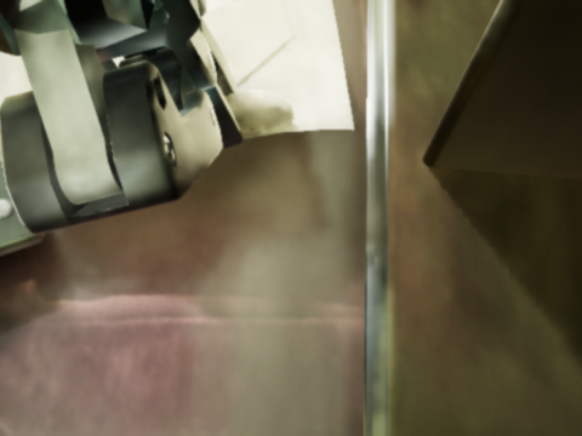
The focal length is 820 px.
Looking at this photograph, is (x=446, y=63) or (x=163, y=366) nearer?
(x=163, y=366)

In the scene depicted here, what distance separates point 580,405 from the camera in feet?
0.828

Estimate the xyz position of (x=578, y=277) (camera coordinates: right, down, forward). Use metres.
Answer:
(0.093, 0.019, 0.269)

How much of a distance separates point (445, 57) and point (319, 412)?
5.35 inches

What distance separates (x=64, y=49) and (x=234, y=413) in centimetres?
14.9

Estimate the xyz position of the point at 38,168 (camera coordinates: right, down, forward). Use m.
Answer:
(-0.041, -0.008, 0.131)

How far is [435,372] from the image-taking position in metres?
0.252

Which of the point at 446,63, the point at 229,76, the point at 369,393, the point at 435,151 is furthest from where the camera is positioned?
the point at 446,63

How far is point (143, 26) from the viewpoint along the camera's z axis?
0.508ft

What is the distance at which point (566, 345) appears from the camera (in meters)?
0.260

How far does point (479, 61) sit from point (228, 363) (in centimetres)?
11.6

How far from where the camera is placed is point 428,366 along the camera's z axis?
25.3 centimetres

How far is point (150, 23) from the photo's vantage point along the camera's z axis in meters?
0.166

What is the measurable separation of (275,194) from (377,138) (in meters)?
0.041

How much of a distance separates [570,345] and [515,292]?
2.3 cm

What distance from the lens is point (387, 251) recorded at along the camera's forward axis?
0.877 ft

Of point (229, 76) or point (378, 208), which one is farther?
point (378, 208)

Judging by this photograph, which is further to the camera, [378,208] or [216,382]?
[378,208]

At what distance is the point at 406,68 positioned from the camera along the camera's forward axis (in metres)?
0.296

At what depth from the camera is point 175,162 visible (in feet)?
0.447

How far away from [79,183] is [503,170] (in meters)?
0.184

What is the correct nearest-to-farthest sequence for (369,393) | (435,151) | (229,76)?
(229,76) < (369,393) < (435,151)

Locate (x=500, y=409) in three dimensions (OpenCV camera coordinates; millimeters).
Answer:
(63, 58, 250)
